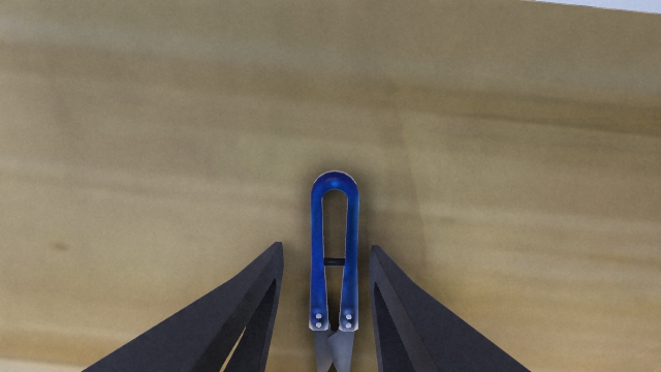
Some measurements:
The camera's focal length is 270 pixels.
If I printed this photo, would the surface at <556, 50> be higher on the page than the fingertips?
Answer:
yes
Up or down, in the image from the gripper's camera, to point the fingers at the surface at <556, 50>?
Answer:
up
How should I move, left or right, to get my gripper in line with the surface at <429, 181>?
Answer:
right
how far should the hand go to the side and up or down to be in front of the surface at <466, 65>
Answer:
right: 54 mm and up: 72 mm
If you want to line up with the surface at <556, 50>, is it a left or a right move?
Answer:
right
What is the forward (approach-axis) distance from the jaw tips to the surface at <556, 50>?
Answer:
29 mm
